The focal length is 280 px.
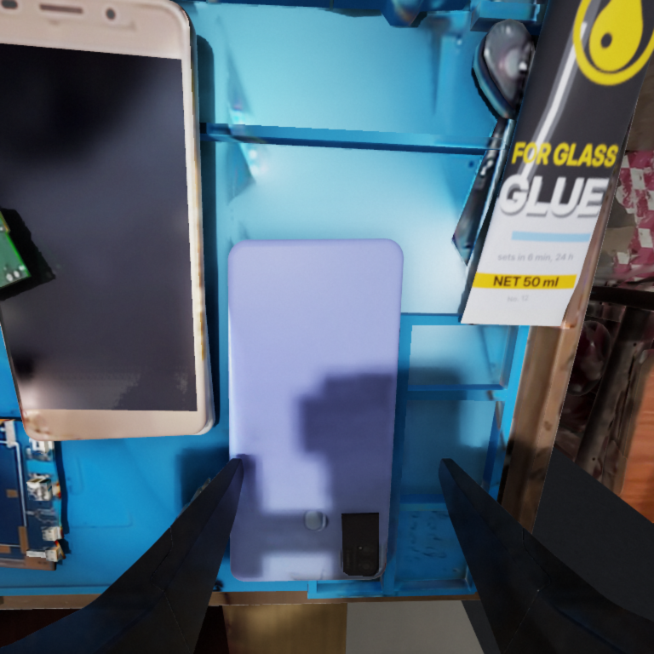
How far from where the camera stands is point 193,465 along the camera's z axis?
138 mm

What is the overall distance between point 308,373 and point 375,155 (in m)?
0.090

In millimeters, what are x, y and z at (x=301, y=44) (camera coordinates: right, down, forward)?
(-9, -101, 102)

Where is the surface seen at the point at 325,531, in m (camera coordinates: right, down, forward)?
(-0.001, 0.097, 0.135)

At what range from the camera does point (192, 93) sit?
0.305 feet

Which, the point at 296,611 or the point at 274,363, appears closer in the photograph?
the point at 274,363

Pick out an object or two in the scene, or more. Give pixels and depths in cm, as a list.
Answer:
- purple phone (330, 315): 11.2 cm

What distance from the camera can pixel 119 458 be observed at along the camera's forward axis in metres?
0.136

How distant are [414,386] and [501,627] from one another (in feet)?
0.261

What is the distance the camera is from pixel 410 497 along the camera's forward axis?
5.71 inches

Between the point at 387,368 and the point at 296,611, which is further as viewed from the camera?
the point at 296,611

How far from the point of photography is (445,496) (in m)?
0.117

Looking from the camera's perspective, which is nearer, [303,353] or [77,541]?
[303,353]

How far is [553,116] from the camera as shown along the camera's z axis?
3.46 inches

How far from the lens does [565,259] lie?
10.7cm

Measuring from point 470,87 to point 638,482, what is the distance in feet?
2.065

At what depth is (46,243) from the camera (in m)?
0.100

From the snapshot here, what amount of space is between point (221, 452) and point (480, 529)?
4.36 inches
